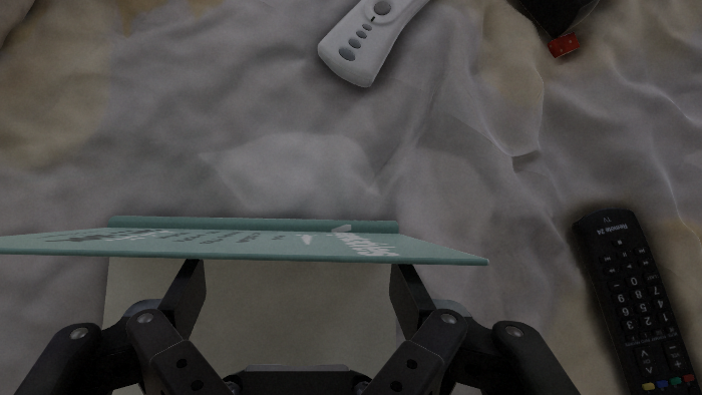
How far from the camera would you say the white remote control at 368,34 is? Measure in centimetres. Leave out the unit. 32.1
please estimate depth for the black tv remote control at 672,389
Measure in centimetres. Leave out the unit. 32.7
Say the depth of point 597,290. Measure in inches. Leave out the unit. 13.3
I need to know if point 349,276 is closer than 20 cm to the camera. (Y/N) N
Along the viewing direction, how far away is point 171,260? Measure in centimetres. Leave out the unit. 27.6
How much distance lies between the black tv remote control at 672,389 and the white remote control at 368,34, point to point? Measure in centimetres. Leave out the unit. 37.5
